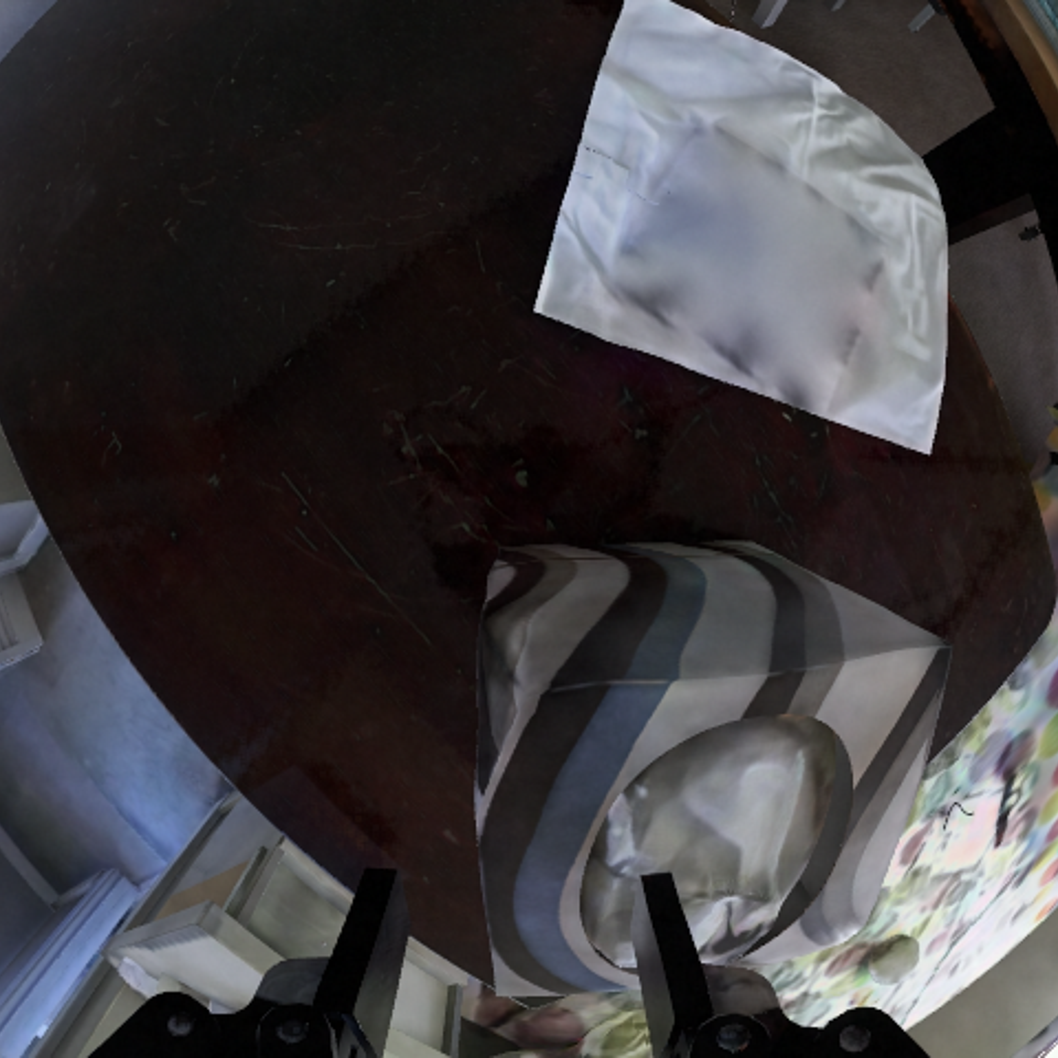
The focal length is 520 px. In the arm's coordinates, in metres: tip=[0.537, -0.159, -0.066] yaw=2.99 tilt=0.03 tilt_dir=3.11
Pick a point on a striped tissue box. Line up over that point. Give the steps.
Striped tissue box: pixel (682, 651)
Spot straight below the gripper: (518, 882)
Error right in the picture ≈ 0.035 m
Error up in the picture ≈ 0.052 m
Picture right, in the arm's axes = (cos(yaw), sin(yaw)) = (cos(2.99), sin(2.99)) = (-0.989, 0.151)
Picture up, in the arm's axes = (-sin(yaw), cos(yaw)) = (-0.151, -0.989)
Move = error right × picture right + error up × picture up = 0.035 × (-0.989, 0.151) + 0.052 × (-0.151, -0.989) = (-0.042, -0.046) m
Goal = tip + move = (0.537, -0.159) + (-0.042, -0.046) = (0.495, -0.205) m
Distance to move = √((-0.042)² + (-0.046)²) = 0.062 m
Lined up before moving (within 0.02 m)? 0.062 ≥ 0.02, so no
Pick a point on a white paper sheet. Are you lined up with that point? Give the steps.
White paper sheet: pixel (735, 206)
Spot straight below the gripper: (518, 882)
Error right in the picture ≈ 0.100 m
Error up in the picture ≈ 0.211 m
Picture right, in the arm's axes = (cos(yaw), sin(yaw)) = (cos(2.99), sin(2.99)) = (-0.989, 0.151)
Picture up, in the arm's axes = (-sin(yaw), cos(yaw)) = (-0.151, -0.989)
Move = error right × picture right + error up × picture up = 0.100 × (-0.989, 0.151) + 0.211 × (-0.151, -0.989) = (-0.131, -0.194) m
Goal = tip + move = (0.537, -0.159) + (-0.131, -0.194) = (0.406, -0.353) m
Distance to move = √((-0.131)² + (-0.194)²) = 0.234 m
Lined up (within 0.02 m)? 0.234 ≥ 0.02, so no
